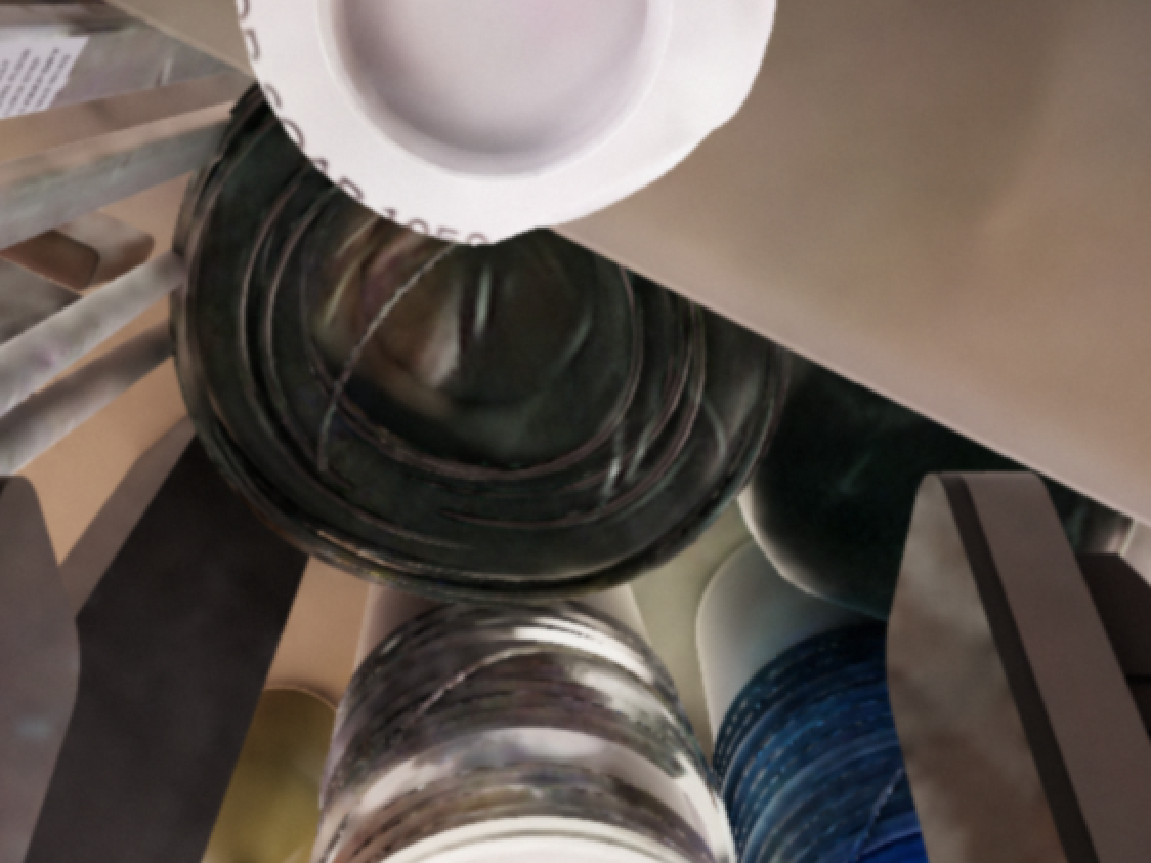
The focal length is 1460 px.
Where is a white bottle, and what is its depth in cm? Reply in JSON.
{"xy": [502, 31], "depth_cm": 19.1}
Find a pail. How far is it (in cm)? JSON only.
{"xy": [633, 650], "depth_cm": 115.8}
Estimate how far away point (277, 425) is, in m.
1.026
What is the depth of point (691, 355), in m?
1.001
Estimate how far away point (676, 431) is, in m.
1.002
